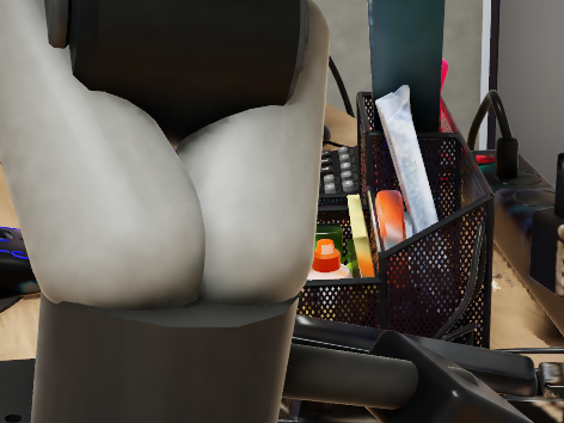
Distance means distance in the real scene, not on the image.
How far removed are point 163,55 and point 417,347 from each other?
4.59 inches

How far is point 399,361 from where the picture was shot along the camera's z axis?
0.258 m

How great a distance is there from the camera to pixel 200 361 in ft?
0.649

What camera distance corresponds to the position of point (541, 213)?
49.7cm

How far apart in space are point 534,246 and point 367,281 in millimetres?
99

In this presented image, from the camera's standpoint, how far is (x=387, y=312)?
1.589ft

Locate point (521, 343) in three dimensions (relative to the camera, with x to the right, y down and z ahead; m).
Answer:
(0.138, 0.076, 0.537)

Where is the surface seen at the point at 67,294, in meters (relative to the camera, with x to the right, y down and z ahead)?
(-0.043, 0.017, 0.199)

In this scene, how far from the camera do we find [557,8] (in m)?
1.820

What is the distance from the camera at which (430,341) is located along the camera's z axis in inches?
17.36

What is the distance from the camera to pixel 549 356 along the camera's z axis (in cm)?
52.1

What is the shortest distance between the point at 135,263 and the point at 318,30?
0.079 metres

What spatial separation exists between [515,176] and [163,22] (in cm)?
50.9

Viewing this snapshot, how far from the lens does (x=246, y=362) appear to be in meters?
0.204

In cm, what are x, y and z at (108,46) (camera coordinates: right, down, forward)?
(-3.4, -3.3, 19.8)

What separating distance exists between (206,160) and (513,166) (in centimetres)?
49.1

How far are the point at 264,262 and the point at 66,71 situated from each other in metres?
0.056

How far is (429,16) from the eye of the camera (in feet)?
1.601
